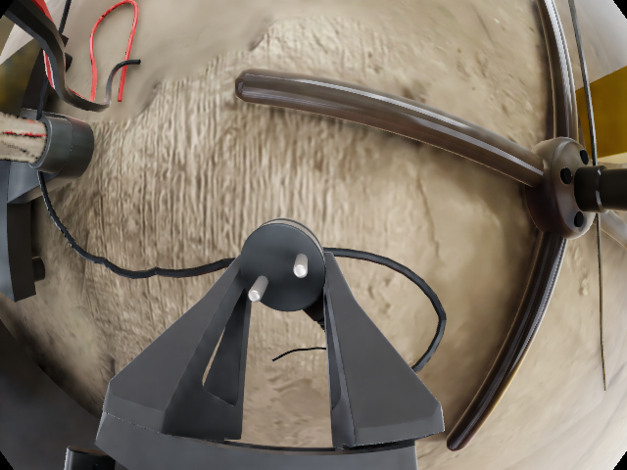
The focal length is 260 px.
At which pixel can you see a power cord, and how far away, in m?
(153, 272), 0.159 m

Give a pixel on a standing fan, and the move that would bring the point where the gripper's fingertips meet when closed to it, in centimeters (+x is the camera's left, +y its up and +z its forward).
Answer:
[554,199], offset (-22.7, 4.3, 5.1)

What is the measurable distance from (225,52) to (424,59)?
19.6cm

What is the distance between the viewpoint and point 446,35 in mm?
198

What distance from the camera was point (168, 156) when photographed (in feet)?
0.70

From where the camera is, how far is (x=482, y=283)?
0.22 m

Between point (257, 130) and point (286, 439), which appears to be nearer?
point (257, 130)

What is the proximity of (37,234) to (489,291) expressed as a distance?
0.58 metres

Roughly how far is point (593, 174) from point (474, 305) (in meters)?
0.18

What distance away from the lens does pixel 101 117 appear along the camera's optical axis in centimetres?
21.0

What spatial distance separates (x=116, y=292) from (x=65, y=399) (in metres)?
0.21

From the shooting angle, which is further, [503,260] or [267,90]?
[503,260]

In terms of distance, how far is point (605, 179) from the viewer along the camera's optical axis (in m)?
0.12

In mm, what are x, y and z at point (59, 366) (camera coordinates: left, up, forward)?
(423, -219, 248)

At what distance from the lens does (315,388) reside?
0.775ft

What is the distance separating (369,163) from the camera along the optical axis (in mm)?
214

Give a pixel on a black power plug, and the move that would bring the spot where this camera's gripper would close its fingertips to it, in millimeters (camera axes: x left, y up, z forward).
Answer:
[285,279], offset (-1, -5, -19)

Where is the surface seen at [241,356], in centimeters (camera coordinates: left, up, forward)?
(2.9, -4.8, 9.4)

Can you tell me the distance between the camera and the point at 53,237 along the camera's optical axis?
22.5 centimetres

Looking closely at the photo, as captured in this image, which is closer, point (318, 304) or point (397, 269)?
point (318, 304)
